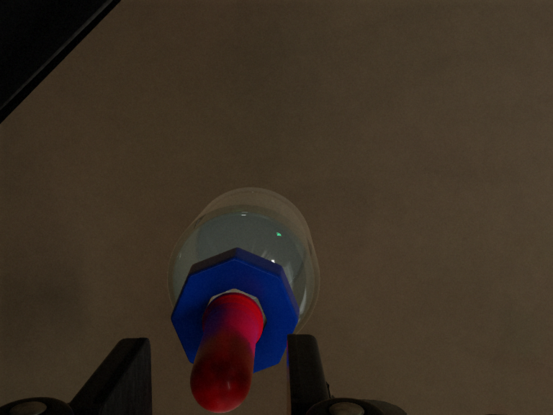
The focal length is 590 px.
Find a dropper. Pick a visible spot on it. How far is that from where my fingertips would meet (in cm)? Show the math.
Where the fingertips would meet: at (219, 378), depth: about 12.8 cm
Dropper: at (232, 382), depth: about 12.3 cm
Ahead = object depth - fingertip depth = 12.3 - 12.8 = -0.5 cm
Right of the fingertips: about 0.3 cm
Down from the fingertips: about -0.1 cm
Total distance = sqrt(ahead^2 + right^2 + down^2) = sqrt((-0.5)^2 + 0.3^2 + (-0.1)^2) = 0.6 cm
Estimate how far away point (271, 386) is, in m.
0.284
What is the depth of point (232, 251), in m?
0.173
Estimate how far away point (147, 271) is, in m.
0.278
